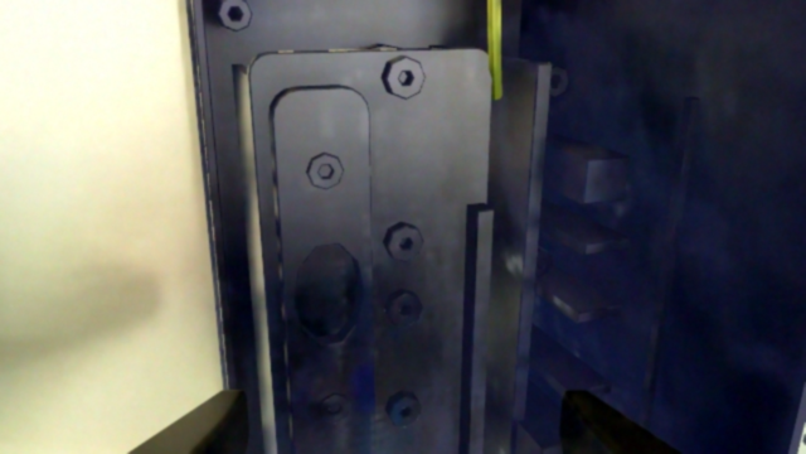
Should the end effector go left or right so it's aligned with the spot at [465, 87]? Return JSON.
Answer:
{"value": "right"}
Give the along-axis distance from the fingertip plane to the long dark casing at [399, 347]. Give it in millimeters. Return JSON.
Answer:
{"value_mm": 24}
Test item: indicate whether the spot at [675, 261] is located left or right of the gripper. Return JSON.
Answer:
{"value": "right"}
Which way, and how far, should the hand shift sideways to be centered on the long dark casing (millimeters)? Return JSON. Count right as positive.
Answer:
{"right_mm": -1}
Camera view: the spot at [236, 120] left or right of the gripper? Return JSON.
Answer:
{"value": "left"}
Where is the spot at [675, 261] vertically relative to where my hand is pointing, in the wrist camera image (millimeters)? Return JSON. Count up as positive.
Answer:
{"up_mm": 27}
